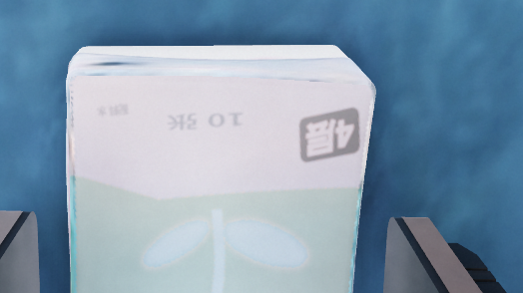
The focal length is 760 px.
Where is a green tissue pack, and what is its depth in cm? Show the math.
Position in the image: (179, 177)
Opposite edges: (70, 212), (360, 212)
Apparent size = 360 - 70 = 290 px
True size ≈ 5.2 cm
Distance from the camera = focal length * true size / apparent size = 760 * 5.2 / 290 = 13.6 cm
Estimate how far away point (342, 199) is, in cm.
13.5
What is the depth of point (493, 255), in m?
0.178
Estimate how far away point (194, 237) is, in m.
0.135
